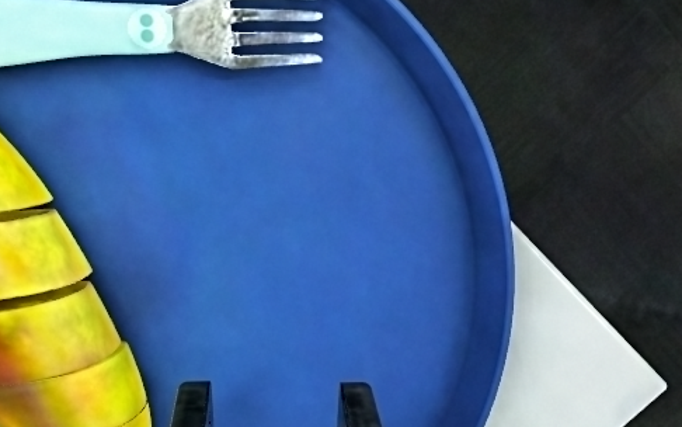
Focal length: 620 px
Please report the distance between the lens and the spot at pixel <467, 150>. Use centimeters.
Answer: Depth: 20.2 cm.
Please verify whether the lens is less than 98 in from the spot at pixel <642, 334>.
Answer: Yes.
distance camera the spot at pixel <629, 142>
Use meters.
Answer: I'd estimate 1.329 m.
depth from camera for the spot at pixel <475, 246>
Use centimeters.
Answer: Depth: 21.3 cm.
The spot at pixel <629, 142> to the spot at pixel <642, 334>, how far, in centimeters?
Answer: Estimated: 41.3 cm.
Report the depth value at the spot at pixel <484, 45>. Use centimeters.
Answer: Somewhere near 126.4 cm.
